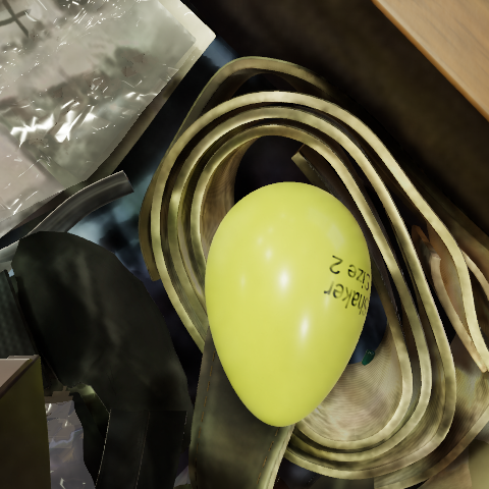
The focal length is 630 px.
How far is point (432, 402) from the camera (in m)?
0.172
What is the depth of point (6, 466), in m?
0.068
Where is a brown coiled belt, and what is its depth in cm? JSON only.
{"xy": [463, 394], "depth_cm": 18.4}
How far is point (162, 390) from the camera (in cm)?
15.3
